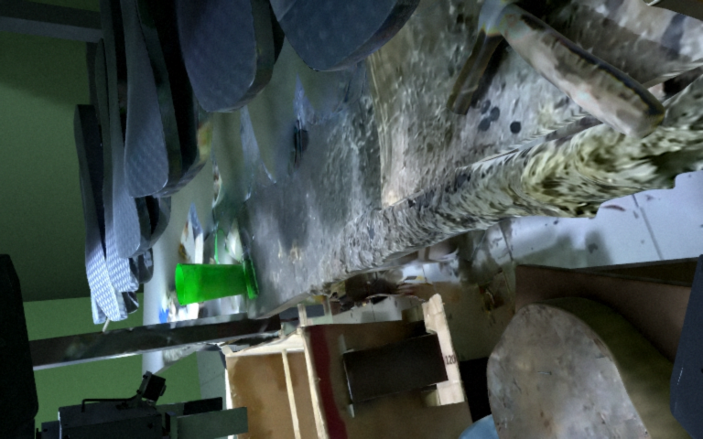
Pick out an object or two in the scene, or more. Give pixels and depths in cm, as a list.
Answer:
- sole [143, 165]: 34.6 cm
- green tumbler [214, 282]: 95.4 cm
- hammer [623, 115]: 32.4 cm
- black block [379, 365]: 87.2 cm

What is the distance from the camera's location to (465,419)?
96.2 cm

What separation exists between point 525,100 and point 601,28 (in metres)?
0.07

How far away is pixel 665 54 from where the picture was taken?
13.09 inches

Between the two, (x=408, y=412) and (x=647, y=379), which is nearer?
(x=647, y=379)

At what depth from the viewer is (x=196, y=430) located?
55.5 cm

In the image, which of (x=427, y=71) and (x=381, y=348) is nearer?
(x=427, y=71)

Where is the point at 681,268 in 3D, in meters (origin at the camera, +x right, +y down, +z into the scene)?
(0.442, 0.066, 0.759)

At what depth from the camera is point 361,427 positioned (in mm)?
853

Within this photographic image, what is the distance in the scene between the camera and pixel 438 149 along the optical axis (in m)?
0.51

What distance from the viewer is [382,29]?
0.17m

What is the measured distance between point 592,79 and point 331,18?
216 millimetres

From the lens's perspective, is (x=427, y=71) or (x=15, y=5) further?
(x=15, y=5)

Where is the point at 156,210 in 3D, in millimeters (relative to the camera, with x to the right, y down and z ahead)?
(-145, -6, 421)

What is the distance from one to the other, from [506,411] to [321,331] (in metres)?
0.36

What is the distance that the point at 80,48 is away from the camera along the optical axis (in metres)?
1.33

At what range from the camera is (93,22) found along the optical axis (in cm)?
104.3

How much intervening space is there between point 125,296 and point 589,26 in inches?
19.39
